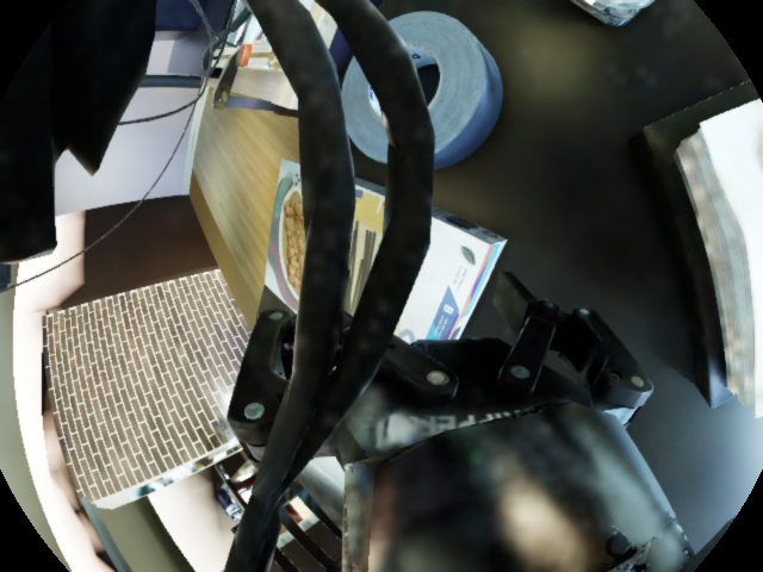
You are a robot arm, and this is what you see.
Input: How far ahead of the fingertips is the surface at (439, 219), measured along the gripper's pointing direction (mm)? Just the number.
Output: 75
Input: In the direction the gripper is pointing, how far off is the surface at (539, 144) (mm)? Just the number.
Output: 70
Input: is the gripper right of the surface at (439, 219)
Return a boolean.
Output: false
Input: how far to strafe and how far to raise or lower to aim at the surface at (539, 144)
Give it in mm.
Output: right: 108; up: 89
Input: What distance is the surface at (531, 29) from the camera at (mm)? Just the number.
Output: 162
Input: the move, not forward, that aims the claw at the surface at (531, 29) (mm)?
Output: right: 110; up: 203
